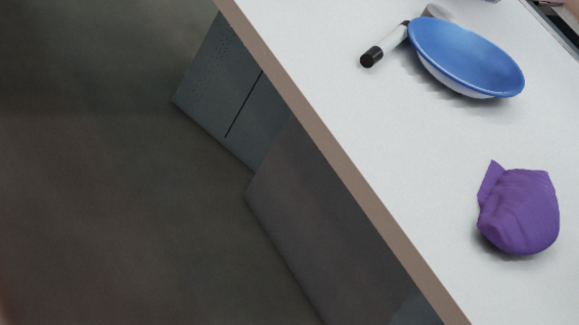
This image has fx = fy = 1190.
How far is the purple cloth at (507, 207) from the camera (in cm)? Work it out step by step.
Physical size ≈ 8.4 cm
Edge pixels: (477, 201), (559, 218)
Size in the image = √((559 - 477)² + (218 - 201)²) = 84 px
Depth = focal length × physical size / size in the image = 1190 × 8.4 / 84 = 119.0 cm
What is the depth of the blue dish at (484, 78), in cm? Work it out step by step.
Physical size ≈ 15.3 cm
Edge pixels: (407, 32), (522, 90)
Size in the image = √((522 - 407)² + (90 - 32)²) = 129 px
Depth = focal length × physical size / size in the image = 1190 × 15.3 / 129 = 141.1 cm
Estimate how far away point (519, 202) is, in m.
1.181
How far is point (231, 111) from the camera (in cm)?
239.6
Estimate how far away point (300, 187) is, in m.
2.197
